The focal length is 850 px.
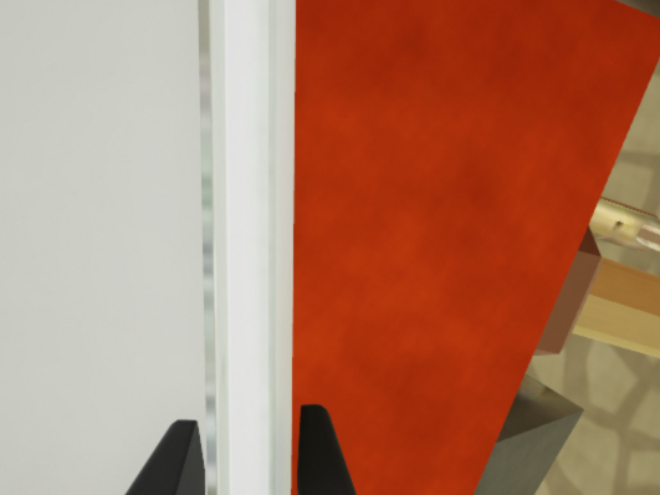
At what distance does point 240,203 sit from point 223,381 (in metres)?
0.019

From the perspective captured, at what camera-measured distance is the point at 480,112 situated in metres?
0.322

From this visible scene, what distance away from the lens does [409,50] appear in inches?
12.00

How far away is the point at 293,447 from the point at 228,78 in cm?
27.7

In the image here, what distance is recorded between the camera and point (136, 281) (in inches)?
5.41

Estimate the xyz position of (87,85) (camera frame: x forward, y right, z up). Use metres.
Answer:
(0.130, -0.037, 0.025)

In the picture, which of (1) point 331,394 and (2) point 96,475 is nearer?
(2) point 96,475

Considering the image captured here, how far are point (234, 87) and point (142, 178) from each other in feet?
0.158

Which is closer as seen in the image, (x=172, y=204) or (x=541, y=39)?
(x=172, y=204)

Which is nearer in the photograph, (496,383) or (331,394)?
(331,394)

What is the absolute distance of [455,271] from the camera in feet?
1.127

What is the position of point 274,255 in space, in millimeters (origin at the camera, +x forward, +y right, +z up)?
(96, -6, -1)

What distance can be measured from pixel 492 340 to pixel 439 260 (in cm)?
4.8

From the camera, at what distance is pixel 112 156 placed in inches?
5.23

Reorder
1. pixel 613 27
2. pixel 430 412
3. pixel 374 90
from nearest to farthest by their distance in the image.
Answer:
pixel 374 90 < pixel 613 27 < pixel 430 412

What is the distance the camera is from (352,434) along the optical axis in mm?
356

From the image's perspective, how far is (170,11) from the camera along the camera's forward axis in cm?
13.0

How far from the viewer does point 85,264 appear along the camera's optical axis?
0.136m

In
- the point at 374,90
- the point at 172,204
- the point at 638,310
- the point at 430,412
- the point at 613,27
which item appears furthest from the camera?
the point at 638,310

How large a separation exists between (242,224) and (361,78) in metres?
0.218

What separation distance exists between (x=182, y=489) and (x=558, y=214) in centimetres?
27.5

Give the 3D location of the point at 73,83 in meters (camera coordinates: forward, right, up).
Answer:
(0.130, -0.039, 0.025)

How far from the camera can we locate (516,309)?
359 mm
